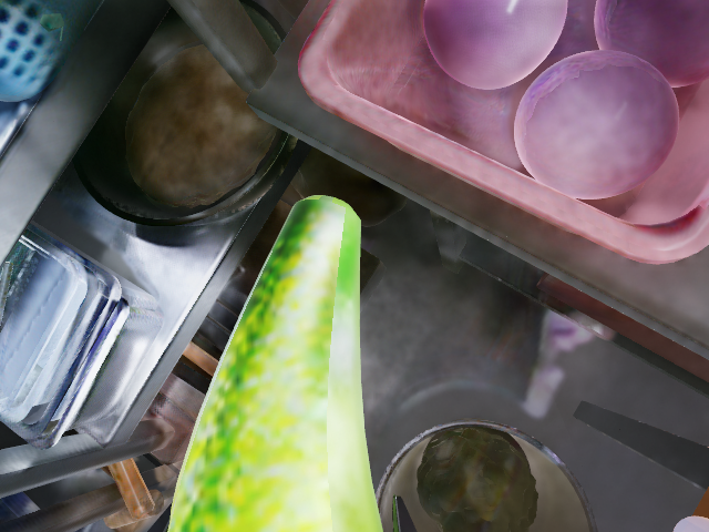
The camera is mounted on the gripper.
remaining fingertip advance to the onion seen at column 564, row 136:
16.0 centimeters
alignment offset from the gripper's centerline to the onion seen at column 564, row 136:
right 10.6 centimeters, up 4.2 centimeters
